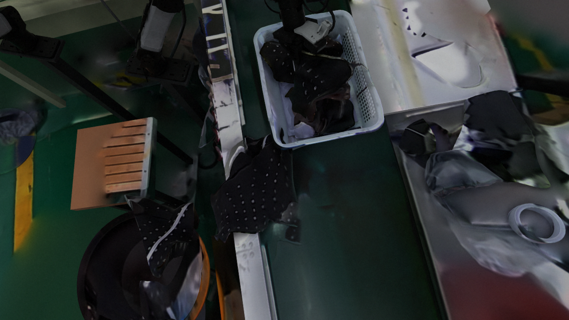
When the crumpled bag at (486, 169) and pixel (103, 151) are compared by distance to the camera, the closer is the crumpled bag at (486, 169).
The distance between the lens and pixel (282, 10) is 877 mm.
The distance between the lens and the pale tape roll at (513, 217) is 959 mm.
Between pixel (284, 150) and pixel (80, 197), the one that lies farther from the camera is pixel (80, 197).
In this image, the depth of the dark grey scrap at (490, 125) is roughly 1050 mm.
